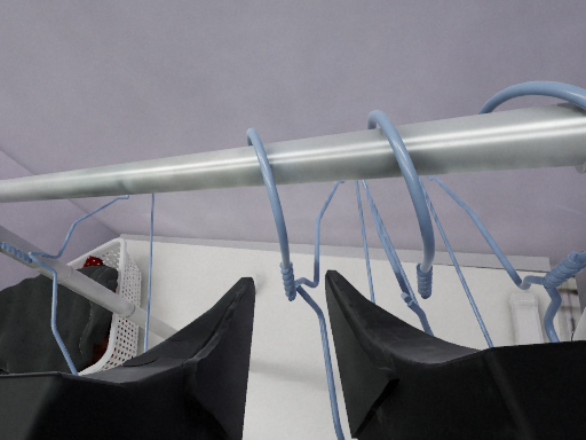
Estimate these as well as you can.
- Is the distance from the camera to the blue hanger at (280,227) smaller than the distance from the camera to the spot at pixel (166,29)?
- Yes.
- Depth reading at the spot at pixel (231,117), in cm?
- That's 49.3 cm.
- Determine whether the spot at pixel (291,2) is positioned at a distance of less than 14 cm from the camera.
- No.
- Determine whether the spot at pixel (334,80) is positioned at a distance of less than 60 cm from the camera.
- Yes.
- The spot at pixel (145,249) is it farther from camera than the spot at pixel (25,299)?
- Yes.
